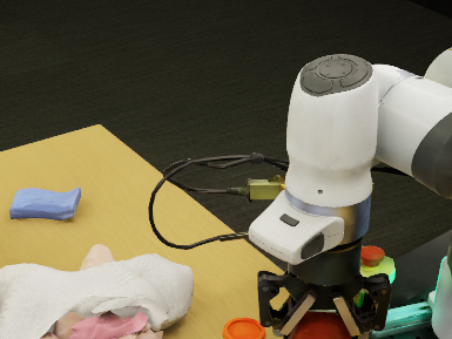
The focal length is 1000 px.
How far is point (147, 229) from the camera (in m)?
1.529
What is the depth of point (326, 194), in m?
0.976
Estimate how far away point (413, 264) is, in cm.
159.1
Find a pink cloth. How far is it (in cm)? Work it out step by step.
Location: (96, 327)
Edge pixels: (70, 335), (144, 327)
Span in pixels = sqrt((144 - 70)**2 + (335 - 327)**2) = 74 px
True span ~ 9.2 cm
Distance = focal length * true span / span in pixels = 1000 * 9.2 / 74 = 124.3 cm
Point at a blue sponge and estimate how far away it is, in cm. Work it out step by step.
Location: (39, 197)
Edge pixels: (11, 204), (78, 203)
Span in pixels = sqrt((78 - 11)**2 + (204 - 203)**2) = 67 px
True span ~ 10.7 cm
Distance = focal length * true span / span in pixels = 1000 * 10.7 / 67 = 159.7 cm
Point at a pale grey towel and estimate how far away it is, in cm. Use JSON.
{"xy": [135, 282], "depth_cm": 126.4}
